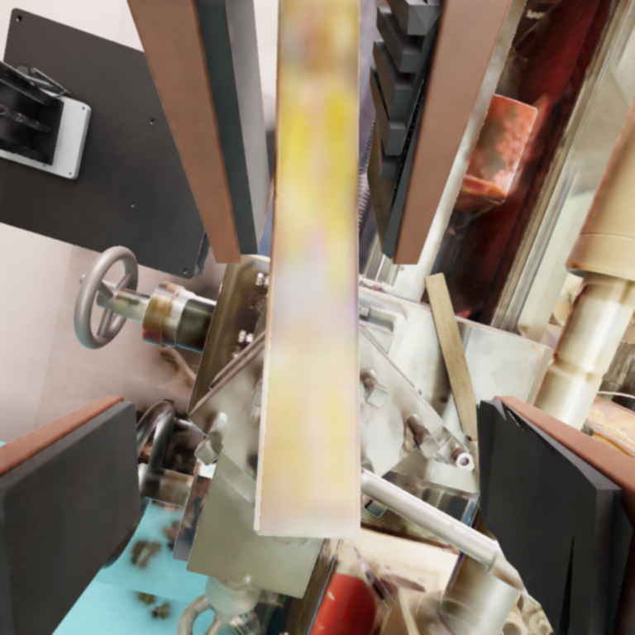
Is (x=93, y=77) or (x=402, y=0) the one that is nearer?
(x=402, y=0)

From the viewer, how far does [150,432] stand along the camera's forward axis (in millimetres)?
571

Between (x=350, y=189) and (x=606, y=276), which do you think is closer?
(x=350, y=189)

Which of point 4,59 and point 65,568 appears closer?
point 65,568

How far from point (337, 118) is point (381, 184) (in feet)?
0.071

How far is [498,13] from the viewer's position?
42 millimetres

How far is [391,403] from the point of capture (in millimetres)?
262

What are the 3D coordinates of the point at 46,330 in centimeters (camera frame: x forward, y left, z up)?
(138.7, 94.1, -4.5)

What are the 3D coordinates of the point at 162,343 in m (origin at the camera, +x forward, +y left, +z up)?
(0.494, 0.192, -0.032)

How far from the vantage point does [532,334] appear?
0.568 m

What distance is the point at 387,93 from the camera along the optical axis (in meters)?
0.054

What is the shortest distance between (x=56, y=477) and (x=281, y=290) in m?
0.047

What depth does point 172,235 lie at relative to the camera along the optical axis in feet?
3.186

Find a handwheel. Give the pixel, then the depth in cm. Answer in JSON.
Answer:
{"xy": [156, 329], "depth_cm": 47.4}

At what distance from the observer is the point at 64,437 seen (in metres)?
0.064

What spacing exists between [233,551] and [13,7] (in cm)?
166.8

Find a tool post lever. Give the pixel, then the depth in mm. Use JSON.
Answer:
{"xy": [418, 510], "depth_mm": 199}

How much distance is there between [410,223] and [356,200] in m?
0.022

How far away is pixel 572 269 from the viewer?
310 mm
